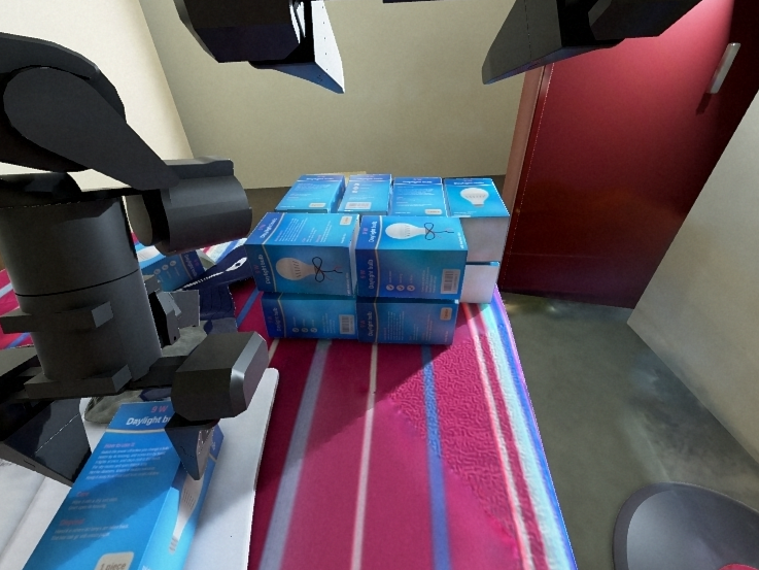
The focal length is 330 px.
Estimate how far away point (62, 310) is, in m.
0.175
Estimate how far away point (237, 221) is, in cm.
24.7
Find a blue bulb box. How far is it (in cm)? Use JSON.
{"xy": [119, 533], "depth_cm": 19.6}
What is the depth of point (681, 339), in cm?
118.3
